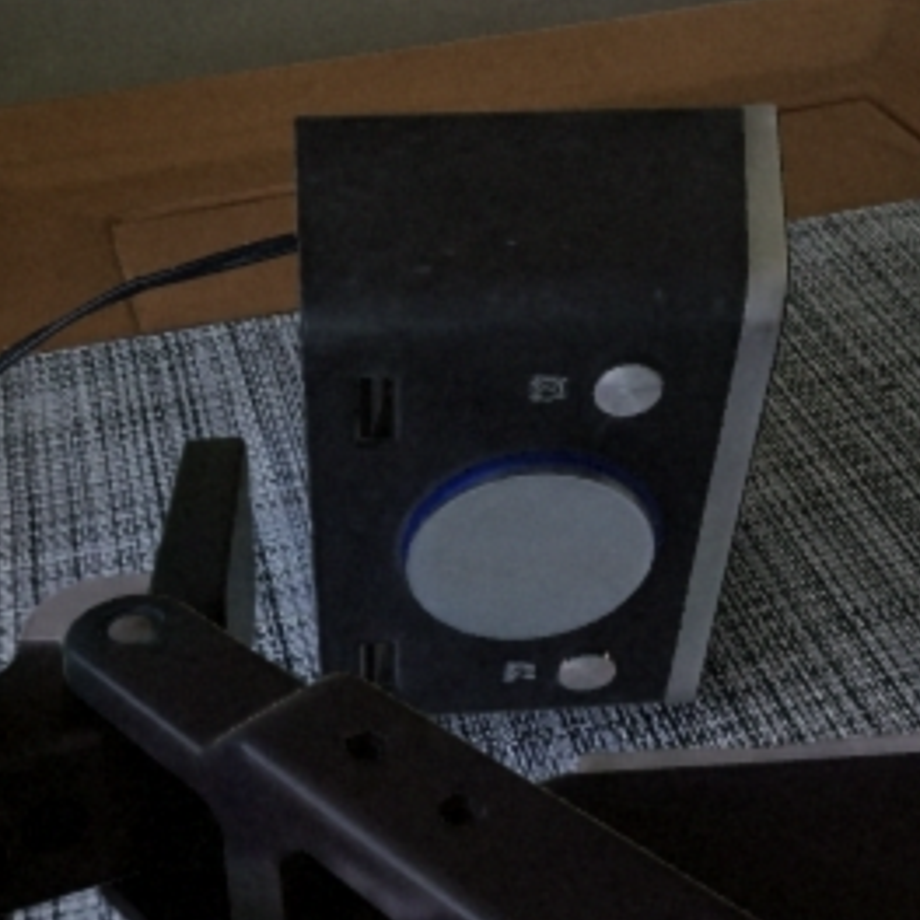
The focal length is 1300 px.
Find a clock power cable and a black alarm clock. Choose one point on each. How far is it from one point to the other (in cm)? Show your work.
Clock power cable: at (26, 344), depth ≈ 24.5 cm
Black alarm clock: at (470, 491), depth ≈ 19.4 cm
Offset in the image plane ≈ 8.4 cm
Depth offset = 24.5 − 19.4 = 5.1 cm
Total distance = √(offset in the image plane² + depth offset²) = √(8.4² + 5.1²) = 9.8 cm
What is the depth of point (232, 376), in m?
0.317
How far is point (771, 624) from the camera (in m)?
0.258
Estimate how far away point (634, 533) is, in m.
0.202
